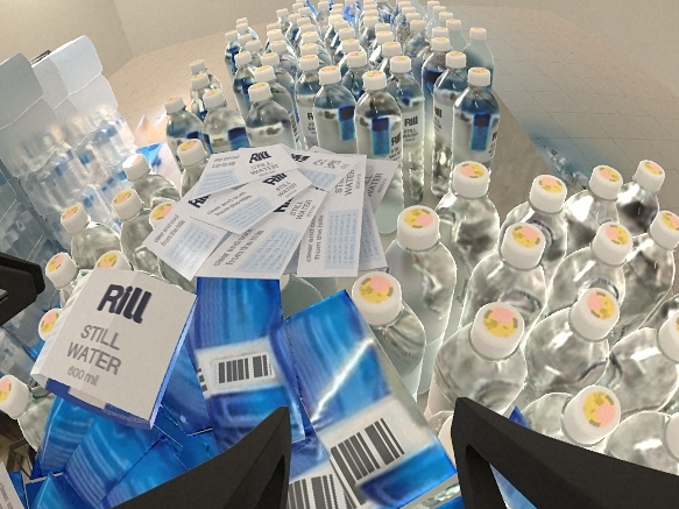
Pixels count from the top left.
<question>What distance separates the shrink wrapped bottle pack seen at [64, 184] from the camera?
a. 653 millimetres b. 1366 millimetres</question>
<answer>b. 1366 millimetres</answer>
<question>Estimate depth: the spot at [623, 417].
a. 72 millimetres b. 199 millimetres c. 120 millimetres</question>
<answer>b. 199 millimetres</answer>
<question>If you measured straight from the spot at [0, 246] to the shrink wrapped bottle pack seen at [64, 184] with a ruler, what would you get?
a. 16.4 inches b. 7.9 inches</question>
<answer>a. 16.4 inches</answer>
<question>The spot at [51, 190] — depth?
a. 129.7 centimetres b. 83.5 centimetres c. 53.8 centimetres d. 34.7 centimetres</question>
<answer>a. 129.7 centimetres</answer>
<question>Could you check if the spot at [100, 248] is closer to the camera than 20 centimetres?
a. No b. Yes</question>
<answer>a. No</answer>
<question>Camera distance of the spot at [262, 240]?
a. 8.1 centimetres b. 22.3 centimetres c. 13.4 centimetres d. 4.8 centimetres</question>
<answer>b. 22.3 centimetres</answer>
